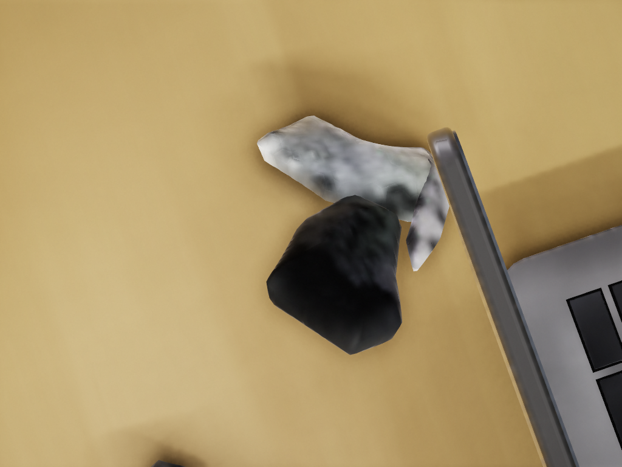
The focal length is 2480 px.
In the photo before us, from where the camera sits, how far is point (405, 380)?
2.063 ft

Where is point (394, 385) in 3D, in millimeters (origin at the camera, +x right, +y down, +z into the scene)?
(21, 38, 629)

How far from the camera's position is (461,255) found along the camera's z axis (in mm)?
635

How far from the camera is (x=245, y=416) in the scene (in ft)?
2.05

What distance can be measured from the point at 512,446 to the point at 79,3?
0.522 ft

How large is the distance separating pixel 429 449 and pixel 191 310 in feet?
0.23

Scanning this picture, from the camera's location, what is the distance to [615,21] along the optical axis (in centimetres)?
64.9

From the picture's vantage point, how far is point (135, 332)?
0.63 meters

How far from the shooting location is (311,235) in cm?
60.7

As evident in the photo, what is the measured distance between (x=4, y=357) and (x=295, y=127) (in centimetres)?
9.4

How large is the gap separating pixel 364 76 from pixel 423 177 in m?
0.04

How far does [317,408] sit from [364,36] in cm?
9.8

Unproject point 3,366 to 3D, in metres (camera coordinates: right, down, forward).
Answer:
(-0.078, 0.034, 0.625)

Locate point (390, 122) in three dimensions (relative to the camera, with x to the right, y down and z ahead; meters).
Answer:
(0.021, -0.029, 0.641)

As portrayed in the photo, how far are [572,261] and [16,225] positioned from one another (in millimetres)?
141

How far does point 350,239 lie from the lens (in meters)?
0.61

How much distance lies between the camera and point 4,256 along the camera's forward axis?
2.068 ft

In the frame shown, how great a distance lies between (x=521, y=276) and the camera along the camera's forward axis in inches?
24.47
